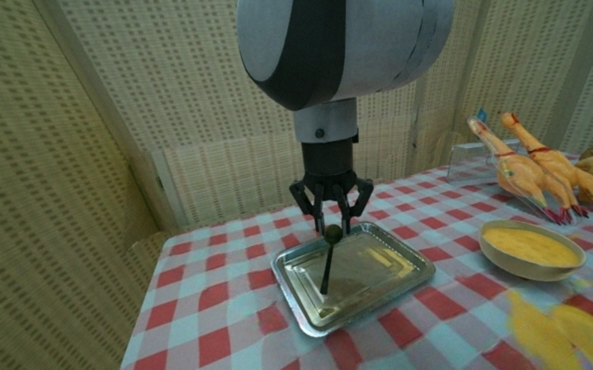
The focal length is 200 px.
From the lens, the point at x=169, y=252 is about 49 centimeters away.
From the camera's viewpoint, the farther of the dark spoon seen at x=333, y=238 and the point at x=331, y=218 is the point at x=331, y=218.
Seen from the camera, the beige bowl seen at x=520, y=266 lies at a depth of 30 centimeters.
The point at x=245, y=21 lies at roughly 13 centimeters from the camera.
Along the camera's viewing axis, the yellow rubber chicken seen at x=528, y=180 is 46 centimeters out.
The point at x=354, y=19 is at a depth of 11 centimeters.
